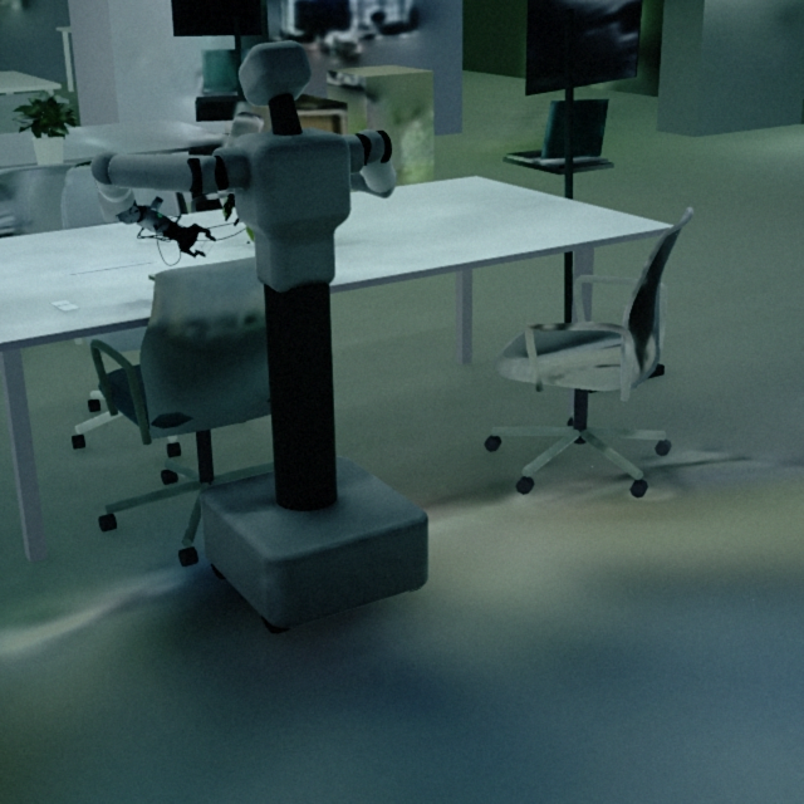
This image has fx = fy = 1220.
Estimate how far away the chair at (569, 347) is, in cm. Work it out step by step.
True size ≈ 50.7 cm
Edge pixels: (508, 342), (659, 355)
Size in the image = √((659 − 508)² + (355 − 342)²) = 152 px
Depth = focal length × true size ÷ size in the image = 1220 × 50.7 ÷ 152 = 406.9 cm
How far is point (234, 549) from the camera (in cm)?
323.5
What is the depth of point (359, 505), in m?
3.305
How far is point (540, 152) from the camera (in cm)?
498.7
